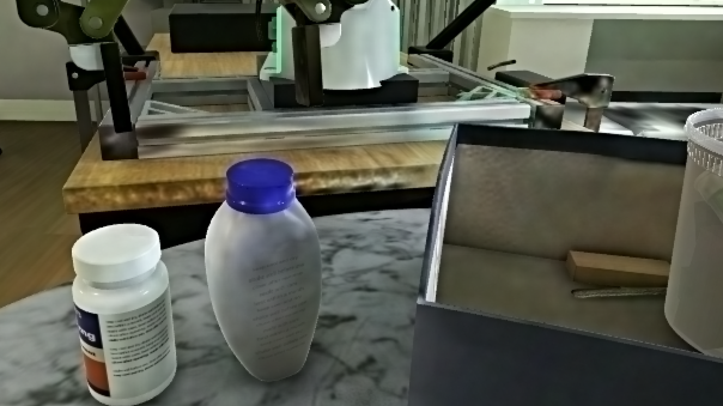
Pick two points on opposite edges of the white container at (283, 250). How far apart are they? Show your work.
Actual span ≈ 6.6 cm
Edges: (209, 291), (321, 289)
Apparent span = √((321 − 209)² + (291 − 289)²) = 112 px
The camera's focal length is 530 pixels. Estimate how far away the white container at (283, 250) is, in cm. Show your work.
Depth = focal length × actual span ÷ apparent span = 530 × 6.6 ÷ 112 = 31.2 cm
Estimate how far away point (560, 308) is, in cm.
39.4
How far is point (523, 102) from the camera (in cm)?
65.0
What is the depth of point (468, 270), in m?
0.442
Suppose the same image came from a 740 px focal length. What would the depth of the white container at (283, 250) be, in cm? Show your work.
Depth = focal length × actual span ÷ apparent span = 740 × 6.6 ÷ 112 = 43.6 cm
